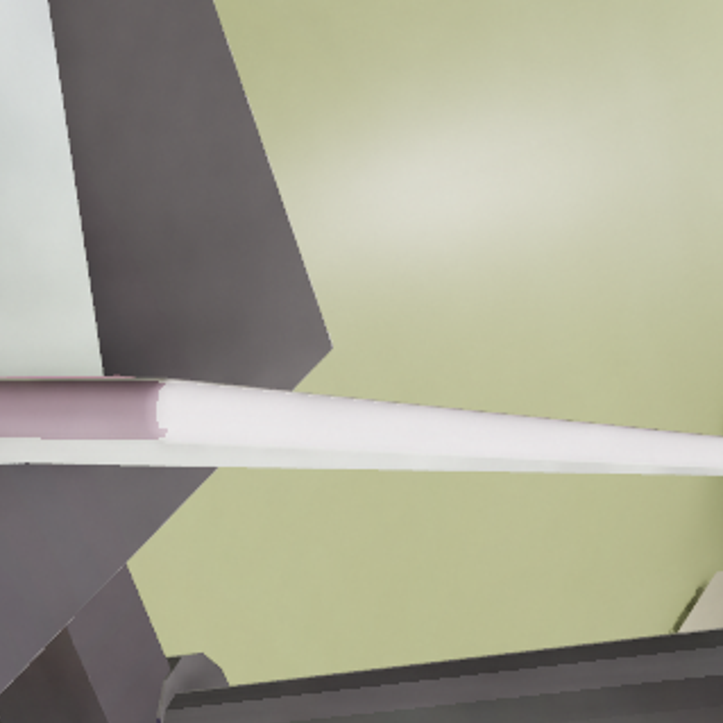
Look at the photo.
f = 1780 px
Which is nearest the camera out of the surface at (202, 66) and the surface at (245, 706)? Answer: The surface at (245, 706)
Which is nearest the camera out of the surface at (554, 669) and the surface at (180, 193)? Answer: The surface at (554, 669)
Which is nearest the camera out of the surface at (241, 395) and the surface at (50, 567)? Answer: The surface at (241, 395)
